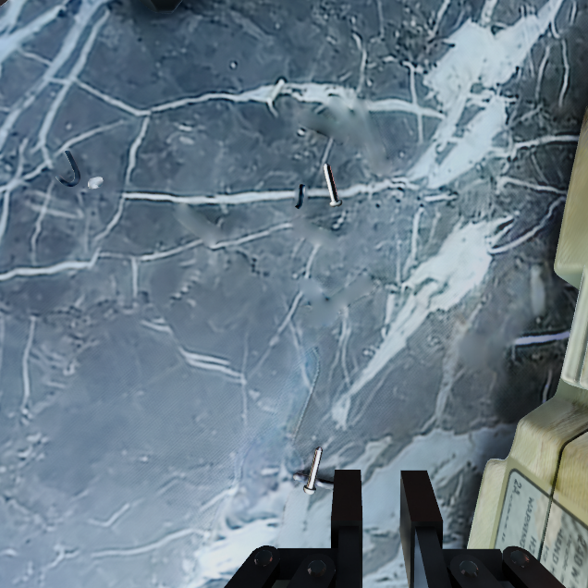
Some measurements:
- Now determine: pixel 431,510 or pixel 563,393, which is farther from the camera?
- pixel 563,393
- Tell me how much more distant pixel 356,473 is than pixel 530,558. Roughly is fine.
- 3 cm
- How far does the camera sit from pixel 542,419? Roughly is fine.
- 12 cm
